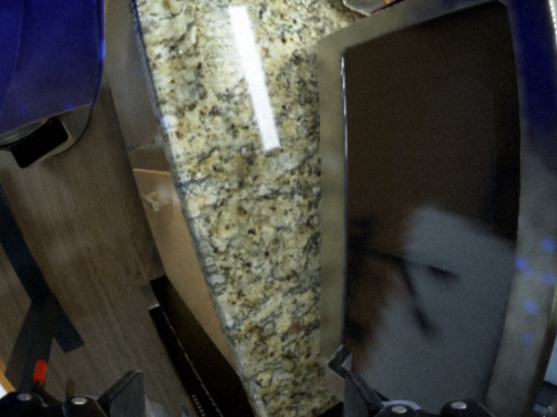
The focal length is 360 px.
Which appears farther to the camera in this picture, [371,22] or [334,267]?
[334,267]

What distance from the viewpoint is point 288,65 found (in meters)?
0.393

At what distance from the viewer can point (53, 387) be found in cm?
108.5

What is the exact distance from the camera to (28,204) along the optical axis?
1006 mm

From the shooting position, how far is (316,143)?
1.384 feet

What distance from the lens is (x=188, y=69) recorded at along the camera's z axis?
0.341 metres

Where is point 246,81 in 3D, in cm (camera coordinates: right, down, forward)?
(-3.4, -13.6, 37.2)

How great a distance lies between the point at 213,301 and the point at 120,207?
893 millimetres

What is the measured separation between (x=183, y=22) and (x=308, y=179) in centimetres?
22.5

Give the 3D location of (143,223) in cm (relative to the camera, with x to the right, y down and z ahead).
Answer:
(-47.1, 5.6, 120.7)

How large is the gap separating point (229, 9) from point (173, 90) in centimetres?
11.3

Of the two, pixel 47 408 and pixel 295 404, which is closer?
pixel 47 408

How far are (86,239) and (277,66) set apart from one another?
3.326 feet

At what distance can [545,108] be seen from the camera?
0.577 ft

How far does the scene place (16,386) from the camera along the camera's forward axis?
0.480 meters

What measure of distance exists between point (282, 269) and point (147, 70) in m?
0.265

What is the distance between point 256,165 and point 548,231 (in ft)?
0.946

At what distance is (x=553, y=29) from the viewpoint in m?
0.159

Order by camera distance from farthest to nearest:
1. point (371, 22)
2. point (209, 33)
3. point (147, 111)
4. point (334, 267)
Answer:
point (147, 111) > point (334, 267) > point (209, 33) > point (371, 22)

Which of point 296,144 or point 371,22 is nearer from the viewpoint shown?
point 371,22

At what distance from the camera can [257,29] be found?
1.214 feet

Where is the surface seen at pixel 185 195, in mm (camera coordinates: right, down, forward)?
(-93, -13, 356)

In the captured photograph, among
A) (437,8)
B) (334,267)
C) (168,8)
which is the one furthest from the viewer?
(334,267)
